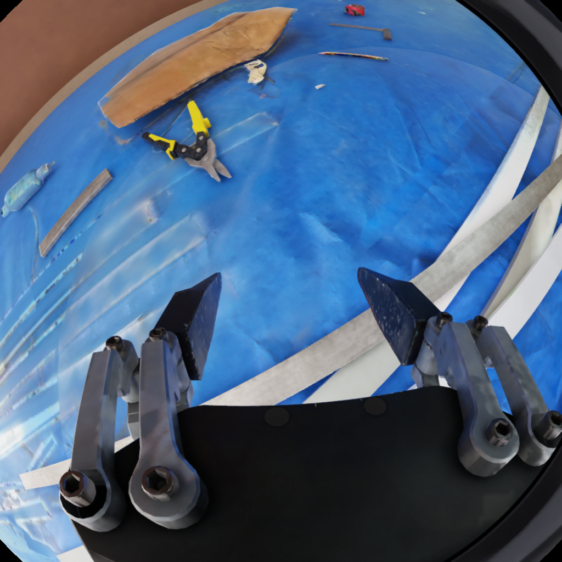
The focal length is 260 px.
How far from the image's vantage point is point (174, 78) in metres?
0.431

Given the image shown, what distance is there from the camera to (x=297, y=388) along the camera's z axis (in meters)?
0.263

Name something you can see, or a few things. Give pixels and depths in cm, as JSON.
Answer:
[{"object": "long grey metal bar", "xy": [332, 346], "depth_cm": 27.1}, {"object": "brown cardboard sheet", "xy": [243, 29], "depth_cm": 44.5}]

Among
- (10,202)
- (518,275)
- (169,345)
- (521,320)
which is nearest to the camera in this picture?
(169,345)

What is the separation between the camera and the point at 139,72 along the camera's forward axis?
472 mm

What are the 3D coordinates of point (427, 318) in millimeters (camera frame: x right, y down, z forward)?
(47, 12, 75)

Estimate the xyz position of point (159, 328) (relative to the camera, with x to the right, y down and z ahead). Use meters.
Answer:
(-0.033, 0.013, 0.066)

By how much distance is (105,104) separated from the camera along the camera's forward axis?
17.38 inches

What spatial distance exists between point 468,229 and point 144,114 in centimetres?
61.5

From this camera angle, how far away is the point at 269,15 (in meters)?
0.434

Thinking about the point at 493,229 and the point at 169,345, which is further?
the point at 493,229

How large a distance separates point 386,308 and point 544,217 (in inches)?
18.43

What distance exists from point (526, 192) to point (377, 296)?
1.432 ft

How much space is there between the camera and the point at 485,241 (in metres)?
0.276

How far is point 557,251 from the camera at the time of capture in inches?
10.05

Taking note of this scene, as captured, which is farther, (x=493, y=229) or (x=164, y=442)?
(x=493, y=229)

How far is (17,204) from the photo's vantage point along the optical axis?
45.7 centimetres

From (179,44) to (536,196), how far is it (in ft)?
3.015
